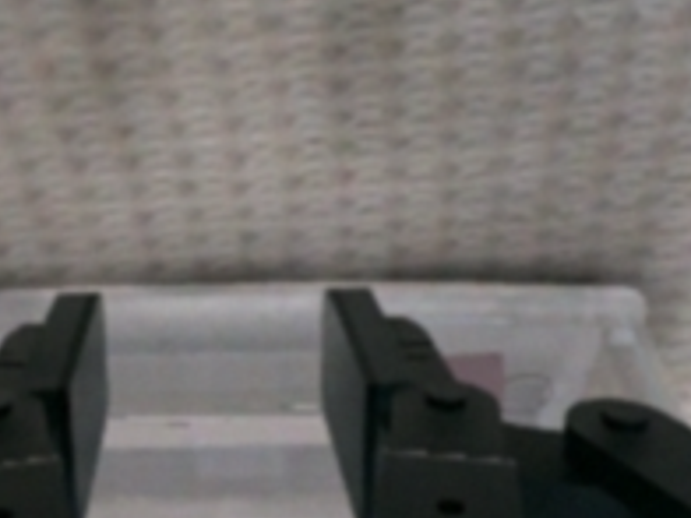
Relative to the camera, pixel 403,459 sits at a depth of 9.5cm.
Relative to the camera, pixel 375,343 sits at a depth of 13.6cm.
Relative to the camera, pixel 322,237 sits at a depth of 23.5cm.
